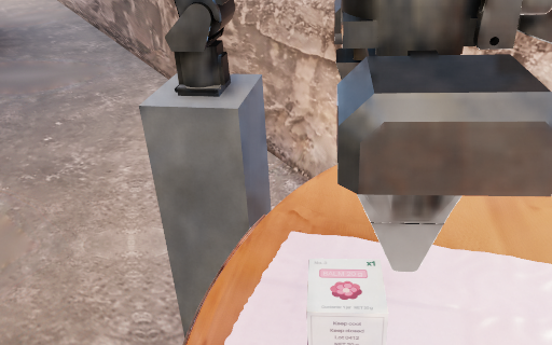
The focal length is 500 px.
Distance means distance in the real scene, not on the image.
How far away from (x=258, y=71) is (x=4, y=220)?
3.072 feet

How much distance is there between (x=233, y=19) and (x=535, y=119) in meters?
1.810

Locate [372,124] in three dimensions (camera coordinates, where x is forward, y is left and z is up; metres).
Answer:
(0.129, -0.025, 0.012)

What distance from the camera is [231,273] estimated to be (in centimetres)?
36.4

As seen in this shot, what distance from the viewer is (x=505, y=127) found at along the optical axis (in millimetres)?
124

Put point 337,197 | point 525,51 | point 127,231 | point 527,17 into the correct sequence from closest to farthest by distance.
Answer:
point 527,17, point 337,197, point 525,51, point 127,231

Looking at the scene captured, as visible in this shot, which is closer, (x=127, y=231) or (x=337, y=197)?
(x=337, y=197)

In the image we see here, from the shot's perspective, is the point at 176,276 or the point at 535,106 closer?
the point at 535,106

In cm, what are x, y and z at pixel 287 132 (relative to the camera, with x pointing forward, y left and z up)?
(166.7, -3.8, 13.5)

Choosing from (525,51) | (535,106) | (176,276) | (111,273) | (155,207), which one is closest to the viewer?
(535,106)

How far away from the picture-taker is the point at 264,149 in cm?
81.5

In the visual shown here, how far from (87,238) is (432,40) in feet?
4.451

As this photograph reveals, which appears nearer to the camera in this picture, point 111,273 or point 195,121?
point 195,121

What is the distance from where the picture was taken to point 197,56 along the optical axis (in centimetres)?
67.3

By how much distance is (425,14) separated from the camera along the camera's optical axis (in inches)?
6.88

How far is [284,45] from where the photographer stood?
1.577 metres

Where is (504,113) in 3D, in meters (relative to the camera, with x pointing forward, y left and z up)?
(0.124, -0.057, 0.015)

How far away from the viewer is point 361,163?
0.133 m

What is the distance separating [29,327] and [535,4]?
3.919 feet

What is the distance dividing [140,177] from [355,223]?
4.487ft

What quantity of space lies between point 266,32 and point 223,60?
1011mm

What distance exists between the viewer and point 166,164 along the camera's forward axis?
71.7cm

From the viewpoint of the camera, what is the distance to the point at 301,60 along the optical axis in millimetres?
1513
